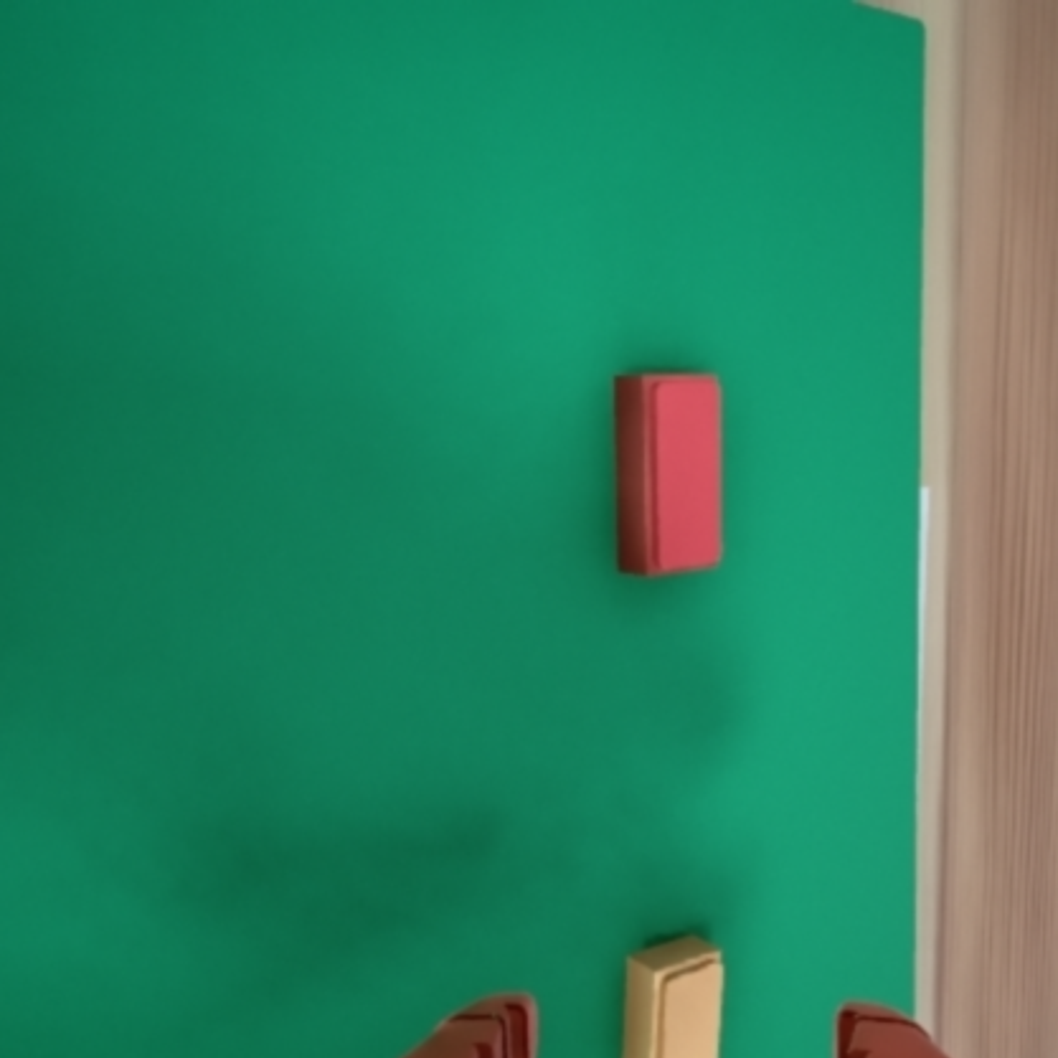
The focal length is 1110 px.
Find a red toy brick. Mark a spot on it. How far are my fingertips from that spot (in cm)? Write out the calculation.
Where the fingertips would meet: at (665, 1020), depth ~ 13.8 cm
Red toy brick: at (658, 412), depth ~ 17.2 cm
Ahead = object depth - fingertip depth = 17.2 - 13.8 = 3.4 cm
Right of the fingertips ~ -0.1 cm
Down from the fingertips ~ -8.2 cm
Total distance = sqrt(ahead**2 + right**2 + down**2) = sqrt(3.4**2 + (-0.1)**2 + (-8.2)**2) = 8.9 cm
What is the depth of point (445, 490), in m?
0.160
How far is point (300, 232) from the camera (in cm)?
14.2
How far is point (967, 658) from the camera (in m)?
0.271
